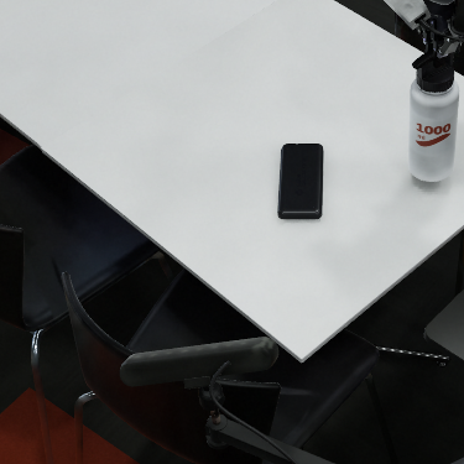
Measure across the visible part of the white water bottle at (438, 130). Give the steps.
Physical size ~ 8.9 cm
Edge pixels: (408, 129), (456, 131)
Size in the image = sqrt((456 - 408)**2 + (131 - 129)**2) = 48 px
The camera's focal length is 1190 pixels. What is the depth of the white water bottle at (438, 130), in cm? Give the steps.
Distance = focal length * physical size / size in the image = 1190 * 8.9 / 48 = 220.6 cm
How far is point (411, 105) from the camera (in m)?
2.176
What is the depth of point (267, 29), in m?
2.666
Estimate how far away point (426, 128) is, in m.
2.179
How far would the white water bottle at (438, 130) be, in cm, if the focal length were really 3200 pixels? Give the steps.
Distance = focal length * physical size / size in the image = 3200 * 8.9 / 48 = 593.3 cm
